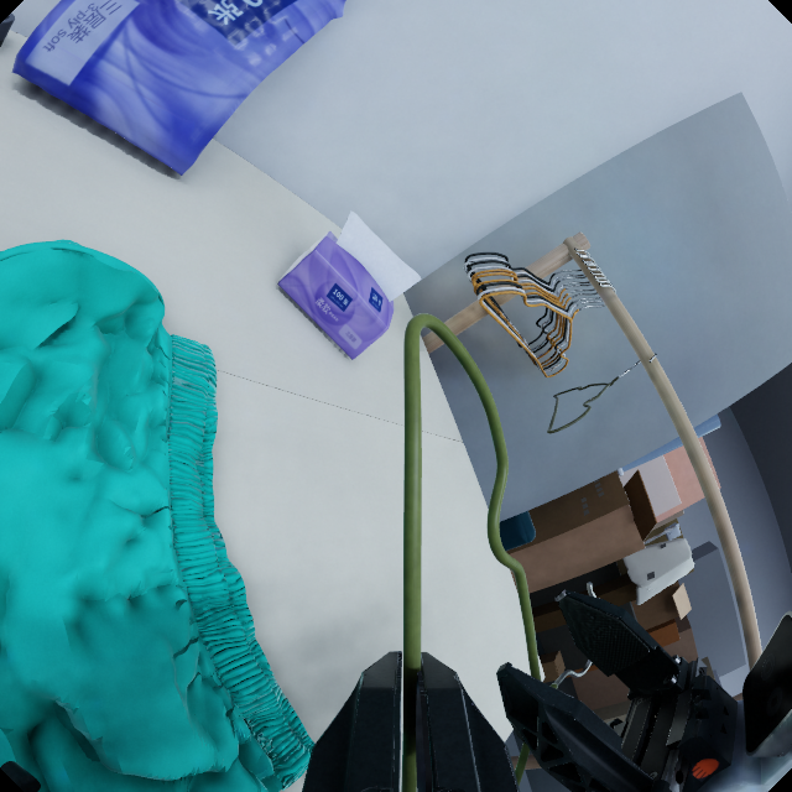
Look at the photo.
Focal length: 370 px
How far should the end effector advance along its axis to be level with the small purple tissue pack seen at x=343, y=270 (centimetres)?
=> 28 cm or so.
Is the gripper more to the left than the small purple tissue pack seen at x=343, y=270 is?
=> No.
